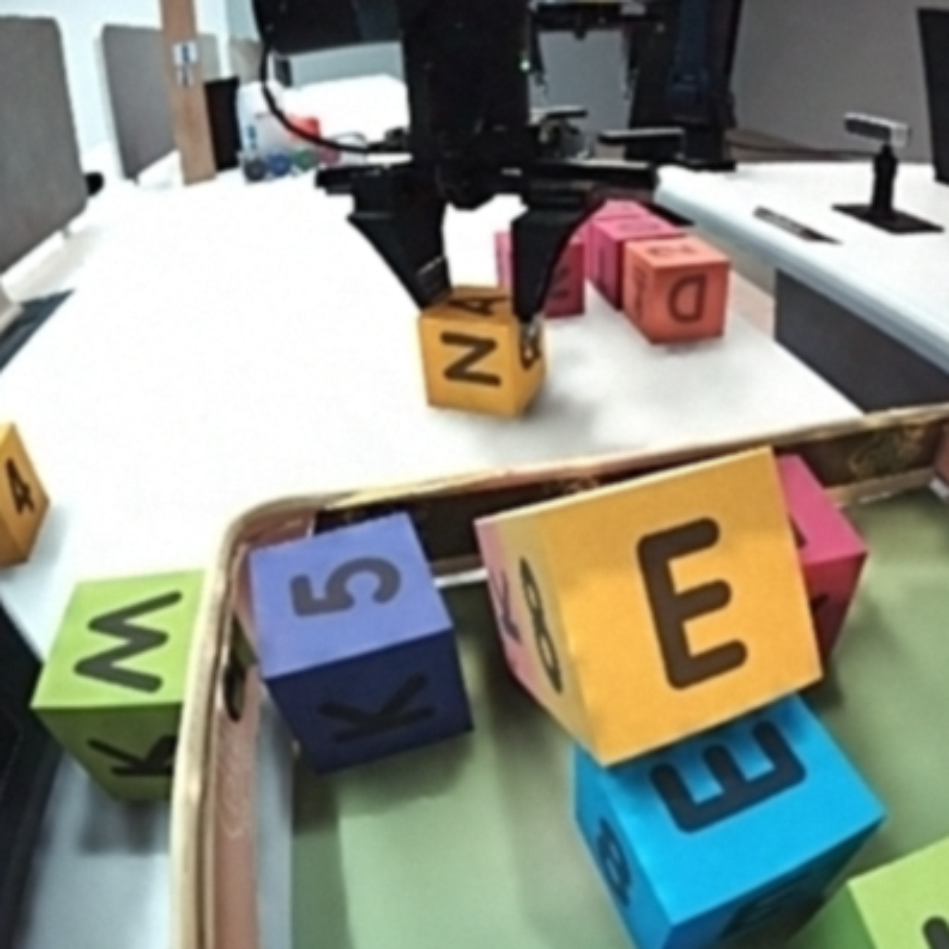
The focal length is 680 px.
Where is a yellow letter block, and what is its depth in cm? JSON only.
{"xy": [492, 379], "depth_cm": 32.4}
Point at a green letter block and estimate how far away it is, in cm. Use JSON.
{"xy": [106, 686], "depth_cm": 13.9}
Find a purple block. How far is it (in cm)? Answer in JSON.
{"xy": [327, 631], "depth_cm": 15.8}
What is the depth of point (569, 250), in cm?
41.7
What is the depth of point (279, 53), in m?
0.246
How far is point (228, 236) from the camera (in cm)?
68.2
